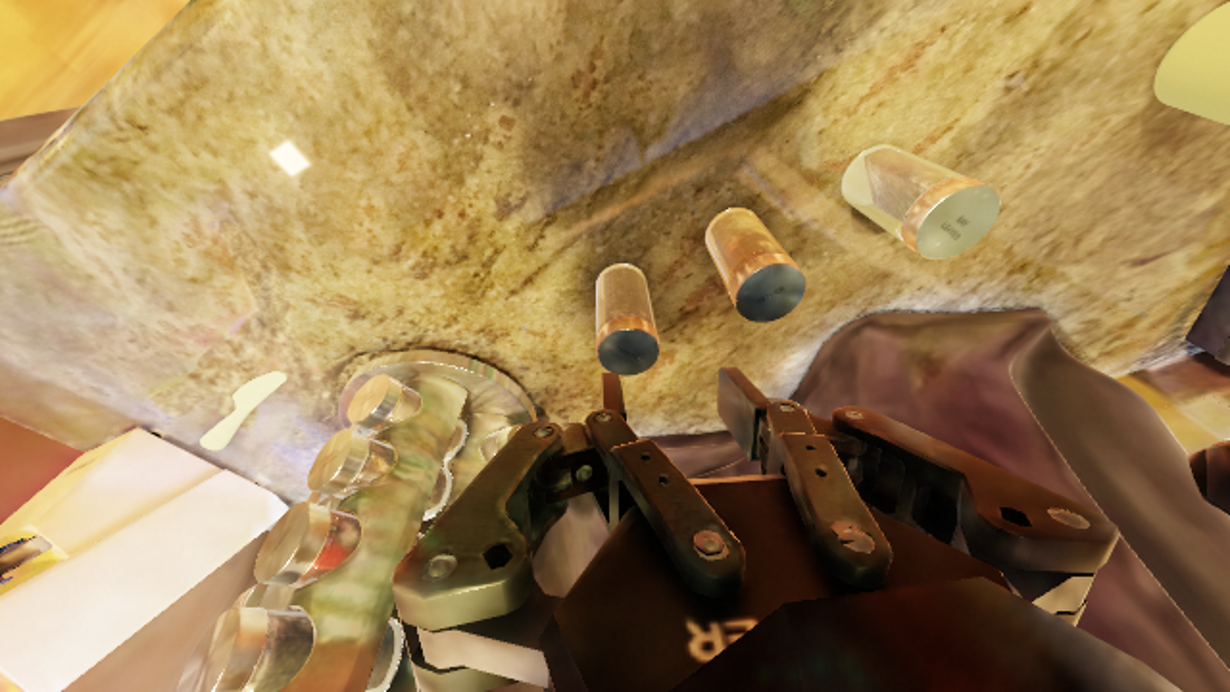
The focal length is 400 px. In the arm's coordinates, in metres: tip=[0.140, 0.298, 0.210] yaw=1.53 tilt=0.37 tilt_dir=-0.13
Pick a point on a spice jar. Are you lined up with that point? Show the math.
Spice jar: pixel (381, 464)
Spot straight below the gripper: (633, 220)
Gap right in the picture ≈ -0.188 m
Gap up in the picture ≈ -0.128 m
Picture right, in the arm's axes = (cos(yaw), sin(yaw)) = (cos(1.53), sin(1.53)) = (0.041, 0.999)
Picture up, in the arm's axes = (-sin(yaw), cos(yaw)) = (-0.999, 0.041)
Move = gap right × picture right + gap up × picture up = -0.188 × (0.041, 0.999) + (-0.128) × (-0.999, 0.041) = (0.120, -0.193) m
New position = tip + move = (0.140, 0.298) + (0.120, -0.193) = (0.260, 0.105) m
Length of the move = √(0.120² + (-0.193)²) = 0.227 m
Lined up (within 0.02 m)? 0.227 ≥ 0.02, so no
